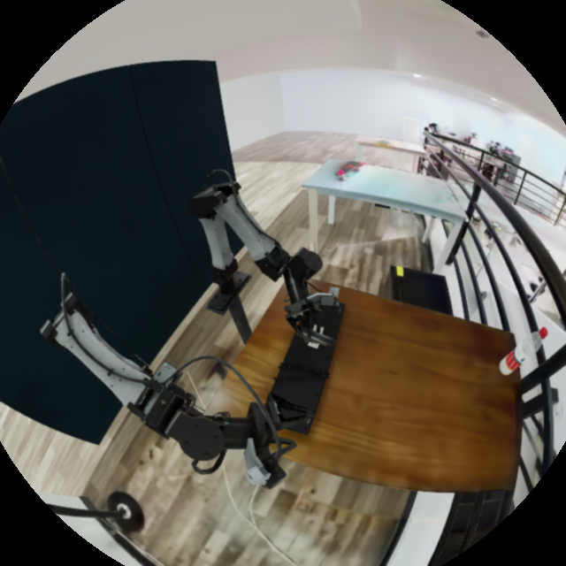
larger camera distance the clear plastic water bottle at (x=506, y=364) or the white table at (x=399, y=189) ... The white table.
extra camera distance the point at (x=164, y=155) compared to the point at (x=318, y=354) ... 50.5 cm.
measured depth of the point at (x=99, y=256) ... 91.1 cm.
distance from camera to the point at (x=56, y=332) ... 21.4 cm.
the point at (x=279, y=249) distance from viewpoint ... 59.9 cm.
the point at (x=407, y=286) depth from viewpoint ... 111.1 cm.
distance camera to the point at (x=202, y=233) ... 166.8 cm.
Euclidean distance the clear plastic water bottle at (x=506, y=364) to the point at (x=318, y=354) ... 66.4 cm.
